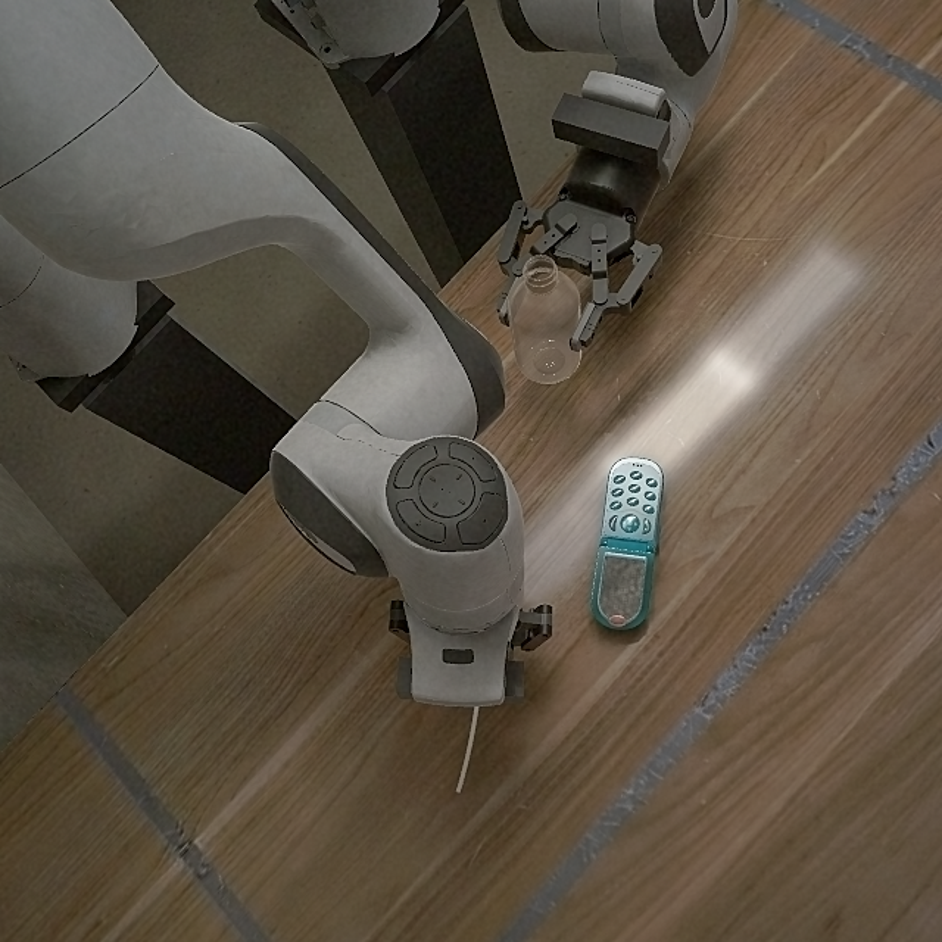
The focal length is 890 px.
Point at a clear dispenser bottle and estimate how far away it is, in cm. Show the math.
Position in the image: (546, 353)
Opposite edges: (509, 319), (579, 319)
Span in the image = 579 − 509 = 70 px
Actual span ≈ 5.7 cm
Depth = focal length × actual span / span in the image = 890 × 5.7 / 70 = 72.5 cm
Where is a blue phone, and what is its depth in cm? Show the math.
Position in the image: (630, 560)
Opposite edges: (616, 629), (641, 458)
Span in the image = √((641 − 616)² + (629 − 458)²) = 173 px
Actual span ≈ 16.0 cm
Depth = focal length × actual span / span in the image = 890 × 16.0 / 173 = 82.3 cm
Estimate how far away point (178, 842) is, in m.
0.84
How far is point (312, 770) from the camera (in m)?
0.83
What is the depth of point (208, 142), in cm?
44.8
